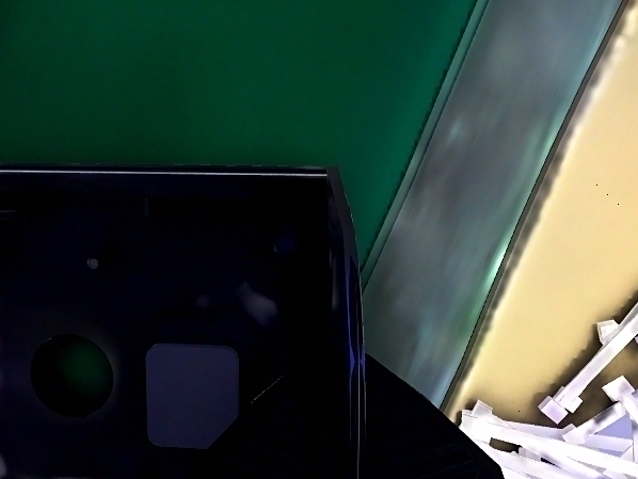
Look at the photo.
Camera-to-point at x=180, y=394 range in mm?
About 147 mm.

Camera-to-point at x=446, y=334 range in mm?
About 163 mm.

Camera-to-point at x=139, y=11 range in mm?
About 164 mm.

Camera-to-point at x=629, y=446 range in mm?
About 147 mm.

Camera-to-point at x=522, y=75 range in mm?
About 152 mm.

